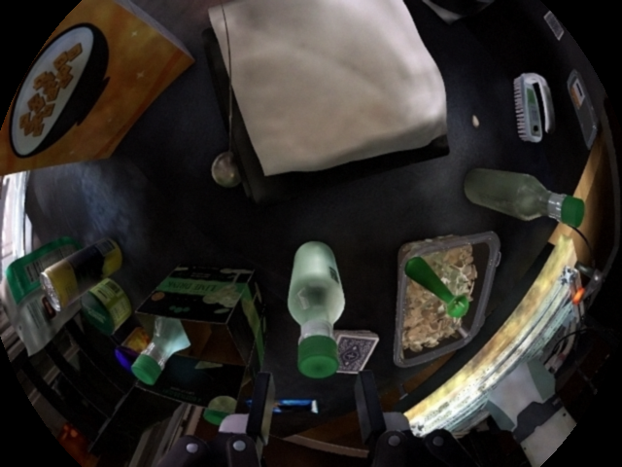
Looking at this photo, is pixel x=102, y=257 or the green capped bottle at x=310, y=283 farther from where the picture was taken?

pixel x=102, y=257

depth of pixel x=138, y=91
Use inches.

6.8 inches

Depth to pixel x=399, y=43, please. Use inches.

5.1 inches

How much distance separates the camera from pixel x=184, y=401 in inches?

5.4 inches

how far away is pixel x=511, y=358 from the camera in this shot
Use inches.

10.4 inches

